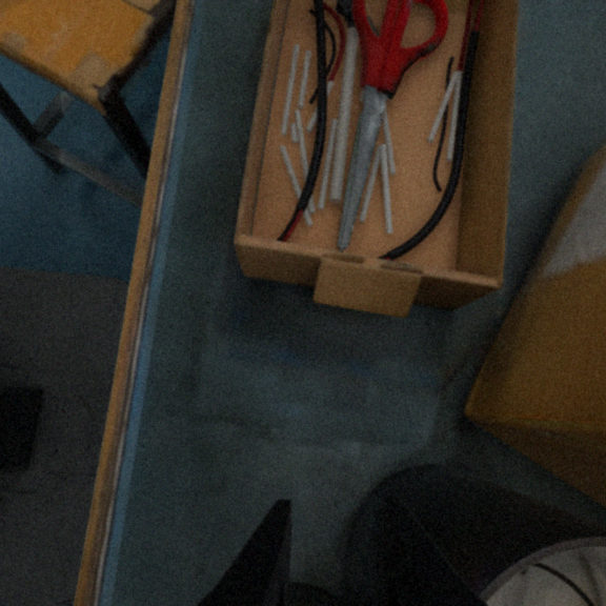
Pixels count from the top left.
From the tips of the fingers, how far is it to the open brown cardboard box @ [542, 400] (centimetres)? 12.5 cm.
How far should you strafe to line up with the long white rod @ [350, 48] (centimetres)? 0.7 cm to the right.
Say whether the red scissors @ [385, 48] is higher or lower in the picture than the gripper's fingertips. Higher.
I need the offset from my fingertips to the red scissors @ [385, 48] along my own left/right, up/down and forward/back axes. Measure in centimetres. 2.8 cm to the right, then 11.2 cm up, then 25.9 cm forward.
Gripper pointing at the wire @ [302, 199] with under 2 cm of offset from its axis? Nope.
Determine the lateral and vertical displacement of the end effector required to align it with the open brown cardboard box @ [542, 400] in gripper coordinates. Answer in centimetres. 8.1 cm to the right, then 2.8 cm down.
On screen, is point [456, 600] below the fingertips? Yep.
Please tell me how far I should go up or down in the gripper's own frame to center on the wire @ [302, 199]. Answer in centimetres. 3.1 cm up.
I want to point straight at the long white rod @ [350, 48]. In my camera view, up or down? Up.
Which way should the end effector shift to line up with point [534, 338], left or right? Right.
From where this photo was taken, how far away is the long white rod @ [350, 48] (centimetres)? 31.3 cm.
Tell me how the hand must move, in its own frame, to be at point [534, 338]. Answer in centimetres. 9.4 cm to the right, then 2.3 cm down, then 13.7 cm forward.
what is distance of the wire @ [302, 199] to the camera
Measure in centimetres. 28.9 cm.
